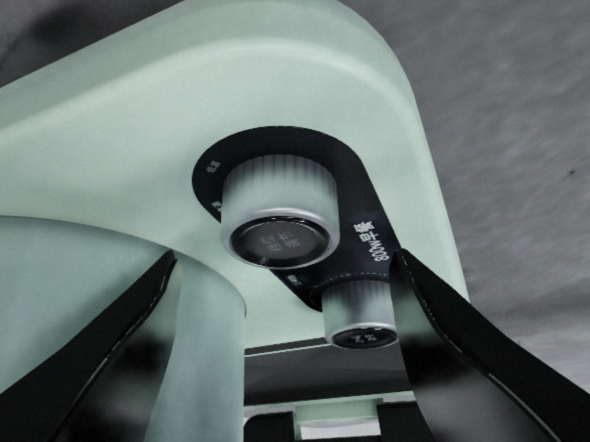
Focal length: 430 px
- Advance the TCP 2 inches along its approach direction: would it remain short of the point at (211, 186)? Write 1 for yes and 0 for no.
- 0
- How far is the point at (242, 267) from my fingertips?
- 2.3 inches
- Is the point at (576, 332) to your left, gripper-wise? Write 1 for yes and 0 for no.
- 0
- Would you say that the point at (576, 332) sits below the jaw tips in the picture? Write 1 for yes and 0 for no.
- 1
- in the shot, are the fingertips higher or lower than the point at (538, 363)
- higher
